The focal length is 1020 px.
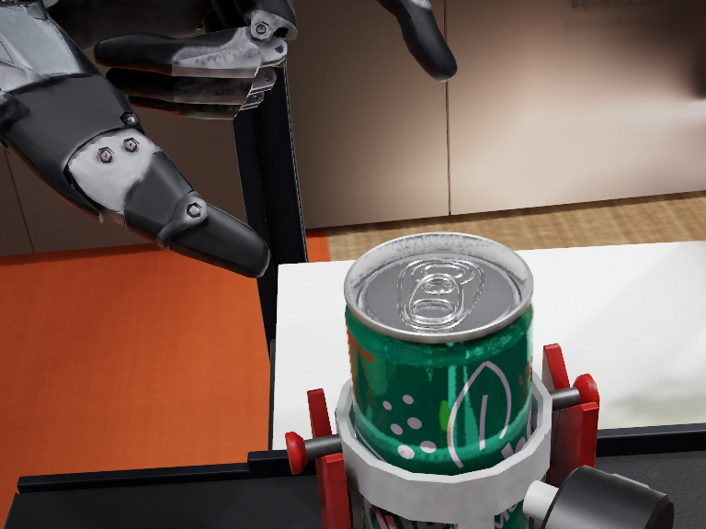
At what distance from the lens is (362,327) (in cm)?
27.1

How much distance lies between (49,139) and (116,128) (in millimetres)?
17

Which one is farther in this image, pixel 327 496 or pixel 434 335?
pixel 327 496

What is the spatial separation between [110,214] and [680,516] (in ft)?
0.869

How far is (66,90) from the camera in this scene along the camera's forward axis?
0.850 feet

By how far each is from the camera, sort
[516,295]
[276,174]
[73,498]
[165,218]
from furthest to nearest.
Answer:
[276,174] > [73,498] > [516,295] > [165,218]

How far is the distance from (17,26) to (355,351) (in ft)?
0.400

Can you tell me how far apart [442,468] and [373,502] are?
24mm

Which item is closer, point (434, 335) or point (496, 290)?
point (434, 335)

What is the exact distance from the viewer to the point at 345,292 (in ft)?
0.907

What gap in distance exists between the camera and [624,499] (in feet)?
0.606

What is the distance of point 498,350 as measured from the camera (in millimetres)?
264

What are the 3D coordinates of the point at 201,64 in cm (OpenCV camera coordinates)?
(-4.3, -5.7, 29.0)

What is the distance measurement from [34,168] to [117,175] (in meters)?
0.021

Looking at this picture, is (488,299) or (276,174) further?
(276,174)

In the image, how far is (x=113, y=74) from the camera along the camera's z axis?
0.302m

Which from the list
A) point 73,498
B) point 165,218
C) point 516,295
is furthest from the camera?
point 73,498

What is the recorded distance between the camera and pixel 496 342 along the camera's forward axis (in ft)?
0.865

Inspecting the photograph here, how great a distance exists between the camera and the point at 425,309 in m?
0.274

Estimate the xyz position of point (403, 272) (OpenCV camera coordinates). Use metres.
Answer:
(0.014, 0.002, 0.290)

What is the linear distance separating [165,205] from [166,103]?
76 mm

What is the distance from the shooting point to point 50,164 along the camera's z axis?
25.5cm

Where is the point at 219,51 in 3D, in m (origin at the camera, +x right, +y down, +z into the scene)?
(-0.038, -0.061, 0.290)
